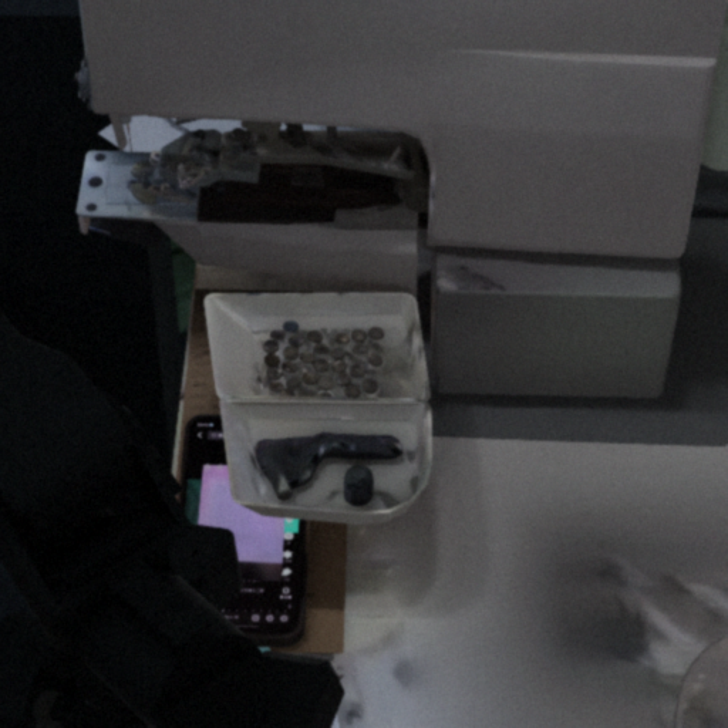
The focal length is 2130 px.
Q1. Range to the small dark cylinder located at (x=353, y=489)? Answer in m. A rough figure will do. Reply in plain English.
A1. Its depth is about 1.2 m.

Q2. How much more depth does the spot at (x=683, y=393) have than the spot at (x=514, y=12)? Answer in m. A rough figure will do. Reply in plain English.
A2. Just about 0.2 m.

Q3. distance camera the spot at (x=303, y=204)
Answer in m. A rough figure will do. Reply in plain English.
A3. 1.4 m or so.

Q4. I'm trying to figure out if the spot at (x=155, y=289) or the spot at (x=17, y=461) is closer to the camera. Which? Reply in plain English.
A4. The spot at (x=17, y=461), it seems.

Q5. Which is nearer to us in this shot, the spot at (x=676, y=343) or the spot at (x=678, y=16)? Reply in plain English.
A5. That would be the spot at (x=678, y=16).

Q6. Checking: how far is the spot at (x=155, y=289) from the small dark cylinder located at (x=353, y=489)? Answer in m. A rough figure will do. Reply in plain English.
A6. That's roughly 0.7 m.

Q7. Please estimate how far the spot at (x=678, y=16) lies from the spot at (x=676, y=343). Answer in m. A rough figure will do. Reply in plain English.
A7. It's about 0.3 m.

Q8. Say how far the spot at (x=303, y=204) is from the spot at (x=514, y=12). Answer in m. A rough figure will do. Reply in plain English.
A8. They're about 0.2 m apart.

